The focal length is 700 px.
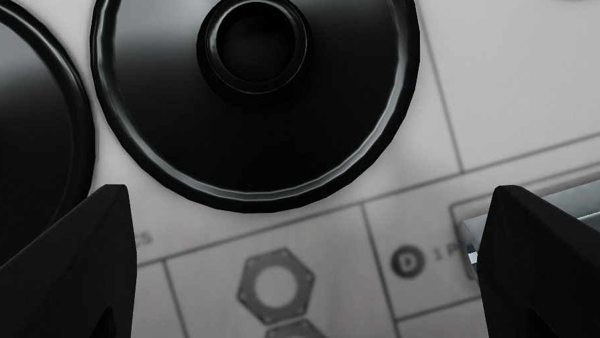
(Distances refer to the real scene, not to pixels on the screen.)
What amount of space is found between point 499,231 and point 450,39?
0.289ft

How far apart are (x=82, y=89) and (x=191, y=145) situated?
1.10 inches

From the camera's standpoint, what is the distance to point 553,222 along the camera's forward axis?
74mm

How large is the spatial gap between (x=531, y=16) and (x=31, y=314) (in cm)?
14.3

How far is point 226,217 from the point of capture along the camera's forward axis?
0.165m

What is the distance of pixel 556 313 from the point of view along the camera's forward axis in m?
0.071

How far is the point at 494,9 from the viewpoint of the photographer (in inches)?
6.47

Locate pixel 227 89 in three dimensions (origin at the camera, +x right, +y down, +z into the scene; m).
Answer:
(-0.016, -0.018, 0.155)

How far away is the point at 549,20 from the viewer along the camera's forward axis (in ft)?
0.543

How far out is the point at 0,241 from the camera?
15.8 centimetres

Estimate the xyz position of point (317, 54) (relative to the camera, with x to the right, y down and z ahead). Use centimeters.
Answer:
(0.4, -2.6, 15.8)

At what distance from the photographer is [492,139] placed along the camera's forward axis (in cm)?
16.8

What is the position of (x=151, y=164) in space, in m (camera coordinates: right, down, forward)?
(-0.034, -0.001, 0.158)

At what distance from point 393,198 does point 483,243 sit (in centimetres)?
7.6

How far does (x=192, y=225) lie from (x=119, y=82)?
0.038 meters

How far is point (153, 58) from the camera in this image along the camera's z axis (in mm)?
156

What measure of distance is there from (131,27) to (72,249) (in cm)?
10.1

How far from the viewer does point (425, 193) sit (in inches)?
6.61
